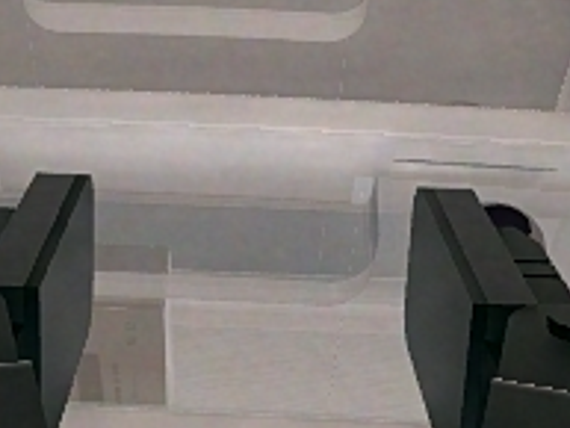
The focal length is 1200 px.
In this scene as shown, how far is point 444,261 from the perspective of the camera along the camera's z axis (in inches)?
5.31

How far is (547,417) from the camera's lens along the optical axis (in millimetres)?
89

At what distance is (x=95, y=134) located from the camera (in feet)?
0.676

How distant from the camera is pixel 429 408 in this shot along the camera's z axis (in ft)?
0.466

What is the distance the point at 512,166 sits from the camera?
0.208 m

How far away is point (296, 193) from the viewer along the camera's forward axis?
0.717 feet
